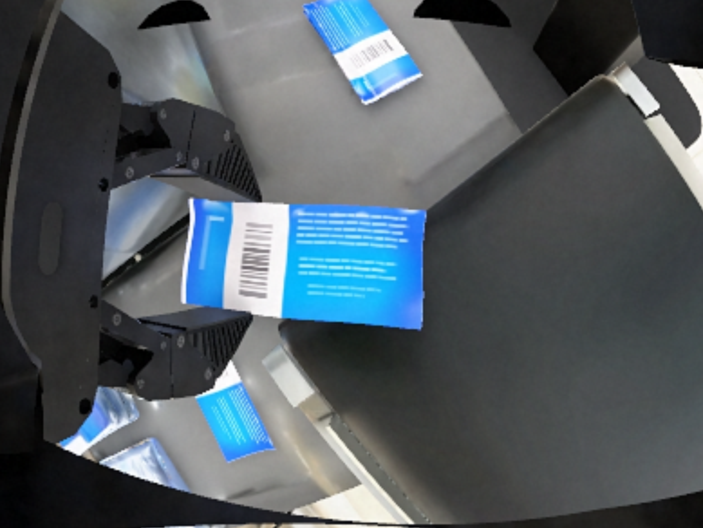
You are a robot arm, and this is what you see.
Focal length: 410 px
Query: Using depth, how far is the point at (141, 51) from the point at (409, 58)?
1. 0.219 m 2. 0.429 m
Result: 1
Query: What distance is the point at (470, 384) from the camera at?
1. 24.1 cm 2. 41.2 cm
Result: 1
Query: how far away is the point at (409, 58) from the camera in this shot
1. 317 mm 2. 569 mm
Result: 1
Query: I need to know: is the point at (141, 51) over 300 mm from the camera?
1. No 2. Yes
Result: 1
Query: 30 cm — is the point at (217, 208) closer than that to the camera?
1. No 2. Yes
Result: 2
